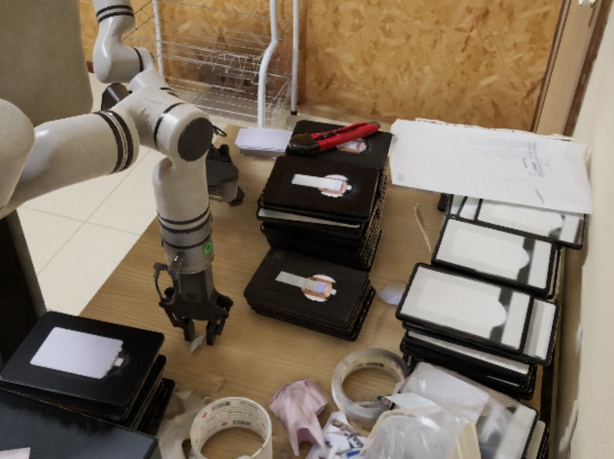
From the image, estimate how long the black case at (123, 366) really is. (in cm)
15.3cm
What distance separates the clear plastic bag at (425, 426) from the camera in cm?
71.2cm
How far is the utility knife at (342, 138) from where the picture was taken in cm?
108.2cm
